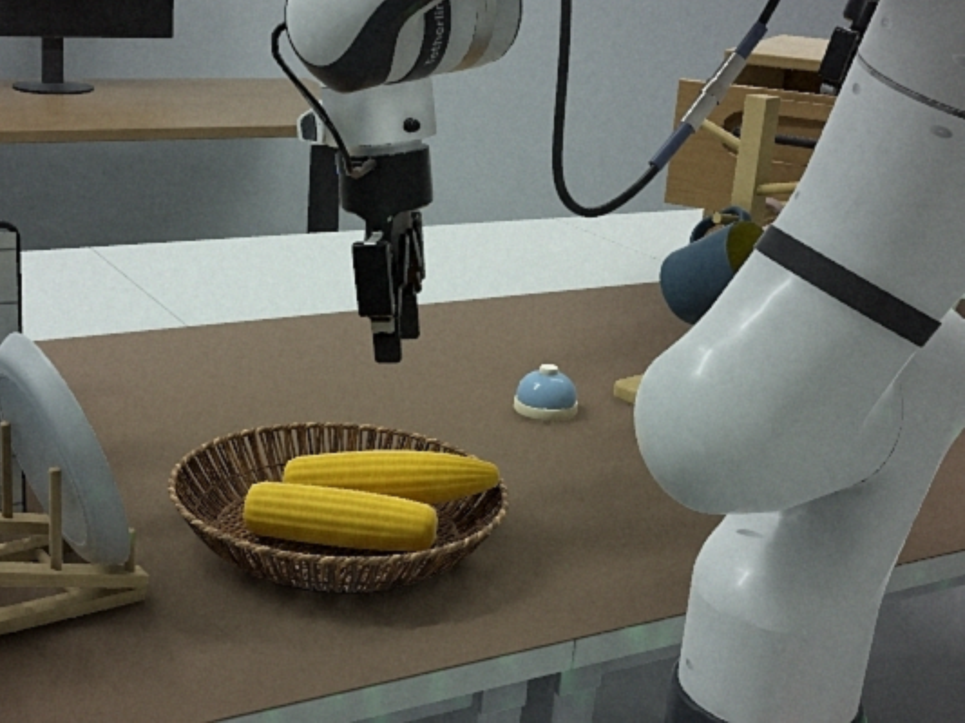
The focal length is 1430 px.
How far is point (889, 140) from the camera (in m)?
0.71
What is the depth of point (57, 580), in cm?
101.3
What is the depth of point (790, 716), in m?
0.84
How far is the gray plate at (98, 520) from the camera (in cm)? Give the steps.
True size ≈ 17.8 cm
Edge pixels: (3, 341), (115, 565)
Size in the image = sqrt((115 - 3)^2 + (565 - 341)^2) = 250 px
Depth = focal length * true size / size in the image = 1430 * 17.8 / 250 = 101.8 cm
